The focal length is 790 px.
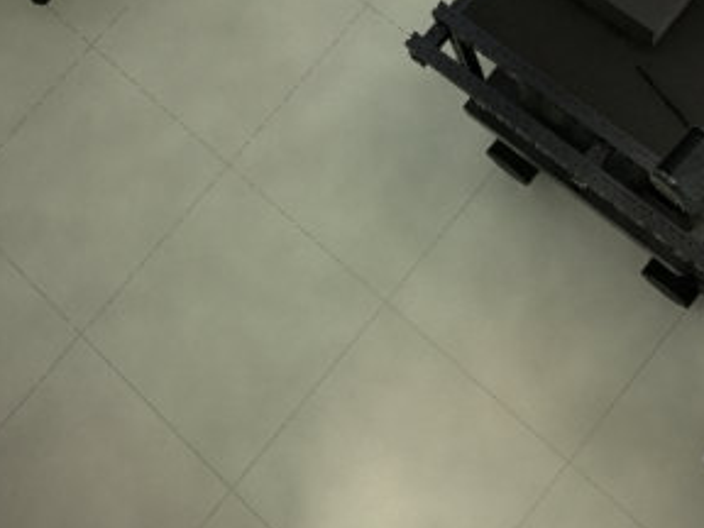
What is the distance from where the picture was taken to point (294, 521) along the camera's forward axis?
209.5cm

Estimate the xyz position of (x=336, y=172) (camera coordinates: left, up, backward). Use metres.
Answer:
(0.038, 0.253, -2.181)

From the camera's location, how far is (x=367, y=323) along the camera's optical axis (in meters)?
2.102

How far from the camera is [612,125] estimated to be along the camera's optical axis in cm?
122.2

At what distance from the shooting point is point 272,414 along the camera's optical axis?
2.146 m

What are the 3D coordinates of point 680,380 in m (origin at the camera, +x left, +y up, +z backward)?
(-0.793, -0.282, -1.860)

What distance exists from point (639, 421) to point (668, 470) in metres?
0.126

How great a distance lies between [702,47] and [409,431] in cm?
120.4

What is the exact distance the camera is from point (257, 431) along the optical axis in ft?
7.060

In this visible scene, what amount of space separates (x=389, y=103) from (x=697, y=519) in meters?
1.292

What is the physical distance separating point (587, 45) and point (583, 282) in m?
0.820

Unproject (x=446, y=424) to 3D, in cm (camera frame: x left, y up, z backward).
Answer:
(-24.1, -39.1, -201.4)

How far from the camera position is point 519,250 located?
6.594 feet

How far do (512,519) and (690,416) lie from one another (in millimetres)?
491

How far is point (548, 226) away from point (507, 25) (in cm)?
78.5

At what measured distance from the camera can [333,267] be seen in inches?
84.59

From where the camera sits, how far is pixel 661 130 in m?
1.221

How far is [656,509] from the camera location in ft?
6.059
